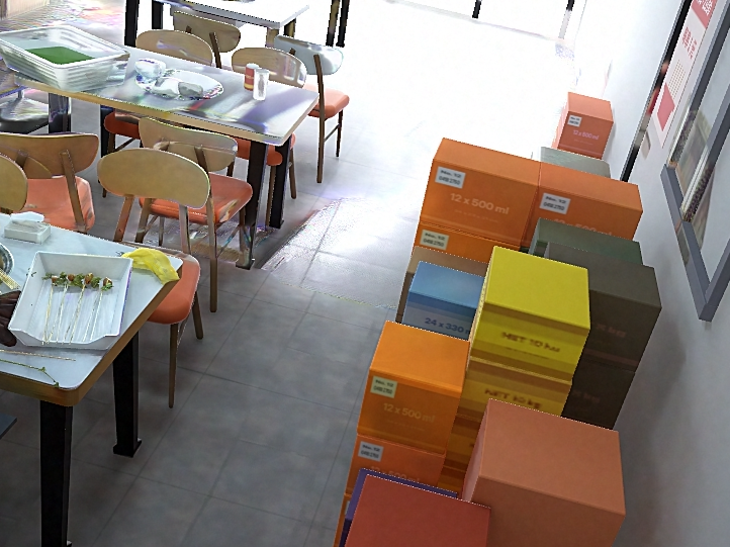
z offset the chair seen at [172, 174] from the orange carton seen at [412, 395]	3 ft
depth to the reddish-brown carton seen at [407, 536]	6 ft
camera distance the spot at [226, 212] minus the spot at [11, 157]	2 ft
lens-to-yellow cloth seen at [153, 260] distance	8 ft
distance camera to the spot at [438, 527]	6 ft
